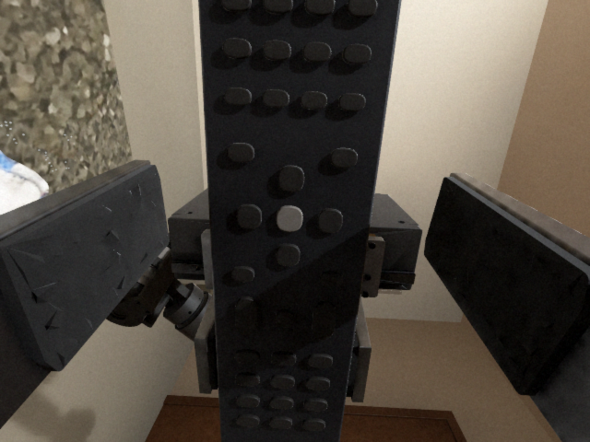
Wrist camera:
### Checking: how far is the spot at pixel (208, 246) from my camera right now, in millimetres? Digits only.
168

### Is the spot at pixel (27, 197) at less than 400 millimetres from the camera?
Yes.

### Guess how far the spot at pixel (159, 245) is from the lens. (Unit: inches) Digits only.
3.1

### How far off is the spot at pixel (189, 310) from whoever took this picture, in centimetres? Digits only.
44.7

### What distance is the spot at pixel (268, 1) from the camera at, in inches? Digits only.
2.4

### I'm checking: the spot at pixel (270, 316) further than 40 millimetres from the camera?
Yes.

